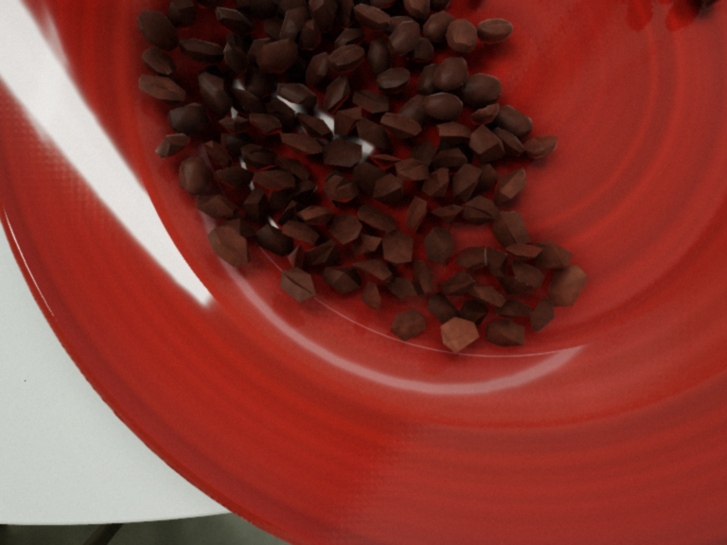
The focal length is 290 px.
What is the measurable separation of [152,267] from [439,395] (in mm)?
79

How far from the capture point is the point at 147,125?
7.7 cm

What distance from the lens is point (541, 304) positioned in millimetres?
82

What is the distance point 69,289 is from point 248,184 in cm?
4.8

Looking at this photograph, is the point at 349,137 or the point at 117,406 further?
the point at 349,137

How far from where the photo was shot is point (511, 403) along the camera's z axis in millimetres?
74

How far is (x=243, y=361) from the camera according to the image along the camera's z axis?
0.070 meters

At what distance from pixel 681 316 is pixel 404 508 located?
87 mm

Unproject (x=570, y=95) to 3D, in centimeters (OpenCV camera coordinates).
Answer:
(6.0, -5.2, 8.7)

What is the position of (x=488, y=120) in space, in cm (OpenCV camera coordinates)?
(3.3, -4.1, 7.9)

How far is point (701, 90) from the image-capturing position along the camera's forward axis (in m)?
0.088

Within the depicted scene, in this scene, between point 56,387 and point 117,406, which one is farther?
point 56,387

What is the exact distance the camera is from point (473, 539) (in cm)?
6.3

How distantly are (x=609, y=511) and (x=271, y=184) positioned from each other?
0.355 ft

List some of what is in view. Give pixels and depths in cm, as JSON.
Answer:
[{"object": "brown bean", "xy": [489, 34], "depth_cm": 7.9}]

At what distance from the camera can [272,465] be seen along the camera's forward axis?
64mm

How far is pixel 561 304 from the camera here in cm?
8.4

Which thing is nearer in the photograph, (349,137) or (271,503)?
(271,503)
